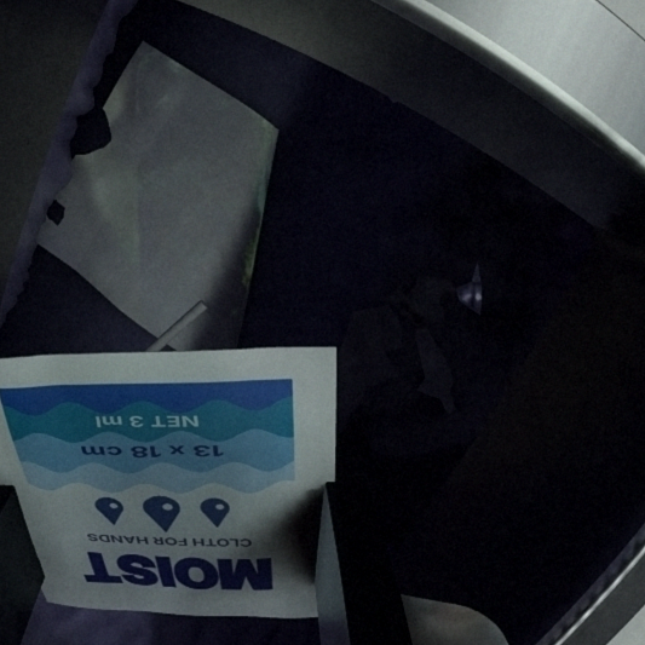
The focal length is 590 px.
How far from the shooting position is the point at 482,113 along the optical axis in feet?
0.366

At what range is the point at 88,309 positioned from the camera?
0.441 meters

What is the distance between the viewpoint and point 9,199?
0.400 feet

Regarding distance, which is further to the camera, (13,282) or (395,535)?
(395,535)

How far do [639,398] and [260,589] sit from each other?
0.099m

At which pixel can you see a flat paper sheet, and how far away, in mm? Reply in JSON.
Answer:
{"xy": [183, 212], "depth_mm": 415}

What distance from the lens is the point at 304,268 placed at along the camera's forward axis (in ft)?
1.528

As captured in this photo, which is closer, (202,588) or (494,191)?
(202,588)

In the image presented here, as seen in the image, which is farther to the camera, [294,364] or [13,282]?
[13,282]

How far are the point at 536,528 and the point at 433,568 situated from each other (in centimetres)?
4.5

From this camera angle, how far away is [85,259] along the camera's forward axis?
1.398 ft

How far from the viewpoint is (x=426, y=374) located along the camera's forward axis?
0.438 m

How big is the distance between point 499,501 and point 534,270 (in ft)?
1.125

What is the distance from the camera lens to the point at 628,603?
0.113m

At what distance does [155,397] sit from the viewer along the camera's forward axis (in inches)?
2.88

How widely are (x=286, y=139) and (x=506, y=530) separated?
34.7cm

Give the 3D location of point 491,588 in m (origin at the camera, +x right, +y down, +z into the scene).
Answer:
(0.048, 0.072, 0.145)

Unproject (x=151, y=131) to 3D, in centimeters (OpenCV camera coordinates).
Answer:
(-12.1, -14.2, 40.0)
